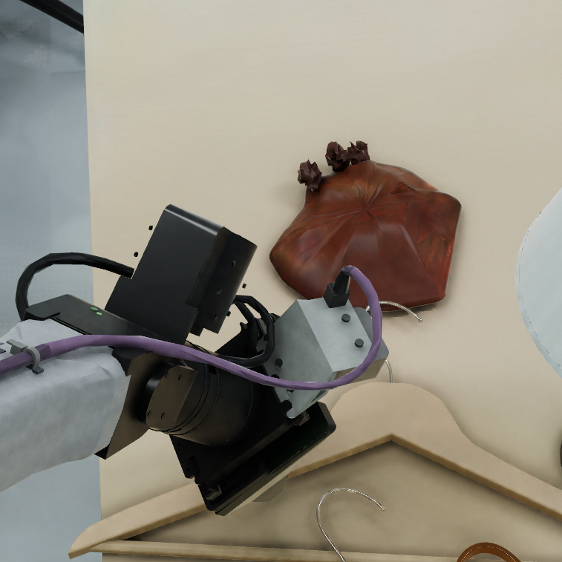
depth reading for the brown leather pouch at (338, 222)	38.0 inches
true distance the pale wooden hanger at (426, 426) to the brown leather pouch at (338, 222)	7.7 inches
the pale wooden hanger at (426, 426) range from camera	34.2 inches
estimated depth of the spot at pixel (497, 239)	39.3 inches
more remote of the spot at pixel (422, 32) and the spot at pixel (304, 224)	the spot at pixel (422, 32)
